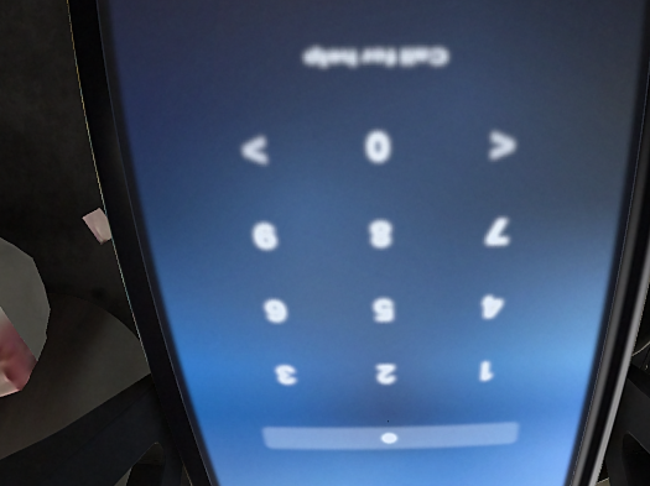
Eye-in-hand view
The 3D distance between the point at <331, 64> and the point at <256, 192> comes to 2.0 cm.
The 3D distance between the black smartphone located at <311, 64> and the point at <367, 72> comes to 0.7 cm.
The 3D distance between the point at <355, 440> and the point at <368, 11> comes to 7.2 cm.
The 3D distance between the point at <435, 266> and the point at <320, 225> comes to 1.7 cm.
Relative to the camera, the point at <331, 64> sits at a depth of 7.4 cm.
